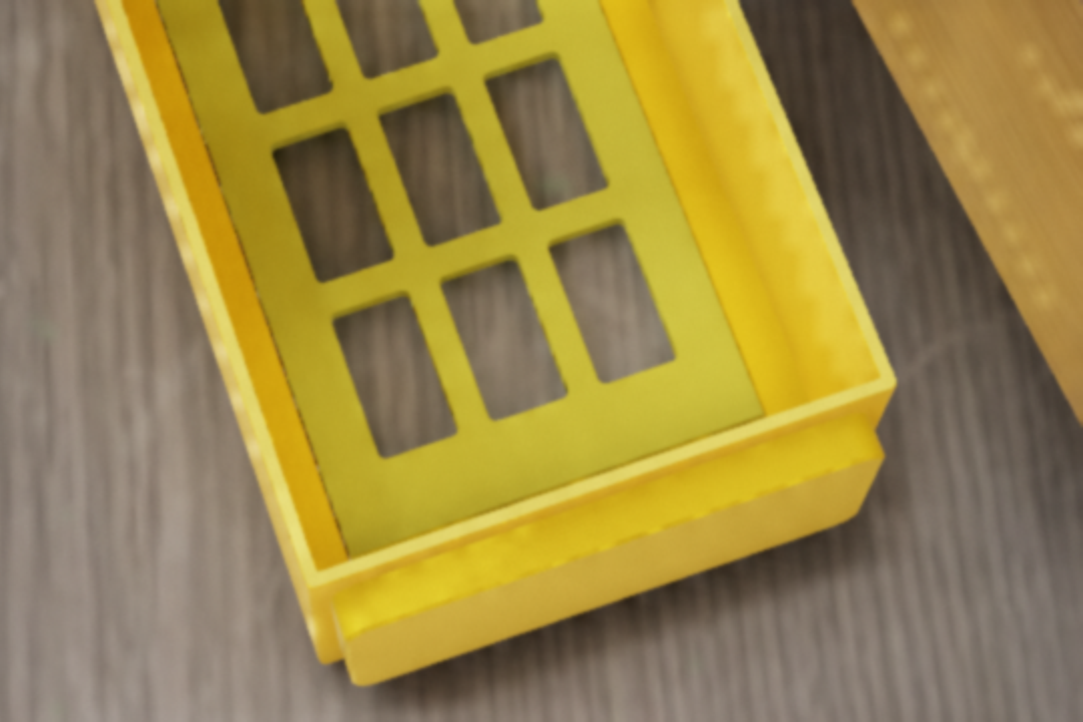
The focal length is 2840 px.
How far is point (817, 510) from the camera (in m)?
0.304
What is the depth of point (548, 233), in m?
0.327
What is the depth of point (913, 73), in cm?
27.3
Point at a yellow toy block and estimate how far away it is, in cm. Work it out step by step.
Pixel: (771, 307)
Edges: (212, 349), (800, 150)
Size in pixels = sqrt((800 - 212)^2 + (349 - 150)^2) = 621 px
Actual size: about 6.5 cm
Distance from the camera = focal length * actual size / size in pixels = 2840 * 6.5 / 621 = 29.7 cm
